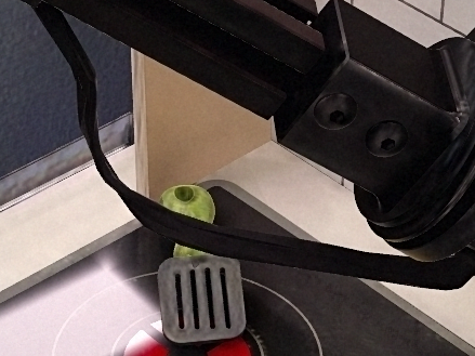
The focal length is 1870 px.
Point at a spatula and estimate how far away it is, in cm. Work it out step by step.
Pixel: (199, 260)
Endpoints: (159, 296), (242, 289)
Apparent size = √((242 − 159)² + (296 − 289)²) = 83 px
Physical size ≈ 3.4 cm
Depth = focal length × physical size / apparent size = 1870 × 3.4 / 83 = 76.6 cm
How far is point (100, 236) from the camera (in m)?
0.808
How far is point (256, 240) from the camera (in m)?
0.441
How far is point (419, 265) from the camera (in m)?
0.448
